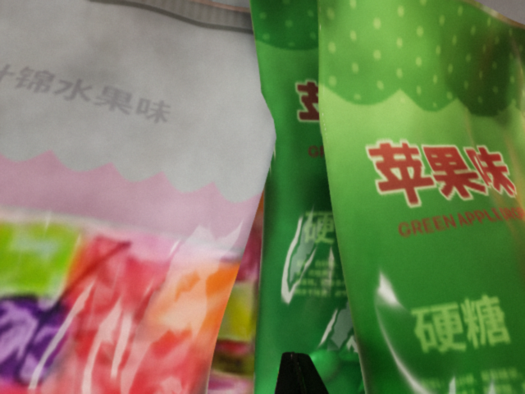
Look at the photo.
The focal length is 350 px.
(1) How far must the fingertips go to be at pixel (372, 77), in centimeters? Return JSON.
Solution: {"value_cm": 8.9}
(2) to point at pixel (135, 184) how must the gripper move in left right and up down
(in centimeters) Return JSON. Count right and down as positive.
Solution: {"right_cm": -4.8, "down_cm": -3.7}
(3) Pixel (502, 149) - right of the hand or not? Return JSON.
Solution: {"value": true}
